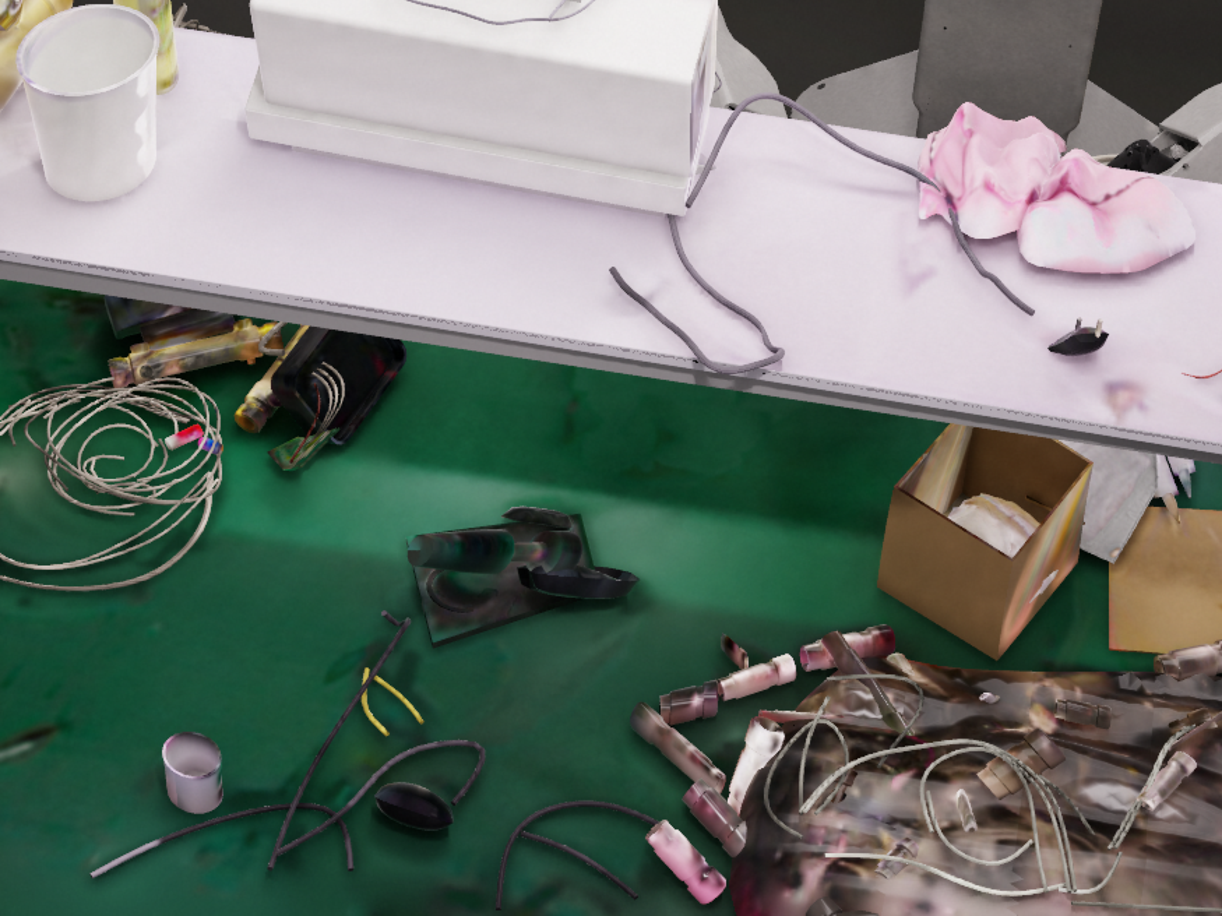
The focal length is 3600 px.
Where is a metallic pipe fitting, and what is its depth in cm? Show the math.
Pixel: (641, 722)
Edges: (632, 710), (722, 788)
Span in pixels = sqrt((722 - 632)**2 + (788 - 710)**2) = 119 px
Real span ~ 11.0 cm
Distance from the camera = focal length * real span / span in pixels = 3600 * 11.0 / 119 = 332.8 cm
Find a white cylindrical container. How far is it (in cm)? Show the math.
Pixel: (91, 133)
Edges: (87, 5), (87, 200)
Span in pixels = 200 - 5 = 195 px
Real span ~ 17.0 cm
Distance from the camera = focal length * real span / span in pixels = 3600 * 17.0 / 195 = 313.8 cm
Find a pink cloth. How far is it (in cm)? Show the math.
Pixel: (1036, 198)
Edges: (924, 146), (1182, 250)
Span in pixels = sqrt((1182 - 924)**2 + (250 - 146)**2) = 278 px
Real span ~ 24.7 cm
Distance from the camera = focal length * real span / span in pixels = 3600 * 24.7 / 278 = 319.9 cm
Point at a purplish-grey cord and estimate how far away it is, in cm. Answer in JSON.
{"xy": [726, 129], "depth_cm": 314.4}
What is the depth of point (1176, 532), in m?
3.525
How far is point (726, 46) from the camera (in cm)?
346.2
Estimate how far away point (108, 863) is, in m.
3.192
